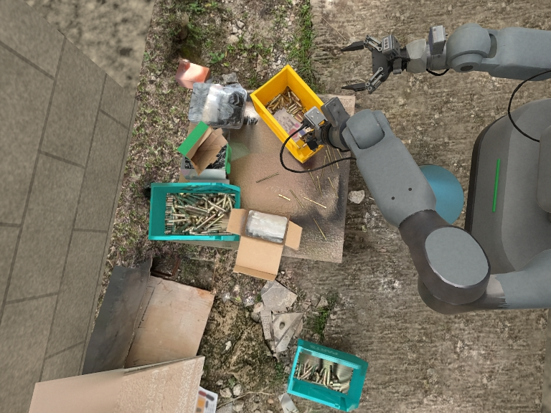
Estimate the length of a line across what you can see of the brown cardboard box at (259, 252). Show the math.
Actual size ≈ 19.1 cm
Opposite edges: (254, 277), (268, 211)
Size in pixels = √((268 − 254)² + (277 − 211)²) = 67 px
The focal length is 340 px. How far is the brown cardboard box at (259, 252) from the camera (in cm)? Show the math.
Distance = focal length × actual size ÷ size in pixels = 340 × 19.1 ÷ 67 = 96.9 cm
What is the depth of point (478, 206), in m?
1.09
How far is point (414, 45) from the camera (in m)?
0.81
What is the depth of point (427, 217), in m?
0.56
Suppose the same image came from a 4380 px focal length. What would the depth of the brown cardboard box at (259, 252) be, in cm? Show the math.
Distance = focal length × actual size ÷ size in pixels = 4380 × 19.1 ÷ 67 = 1248.6 cm
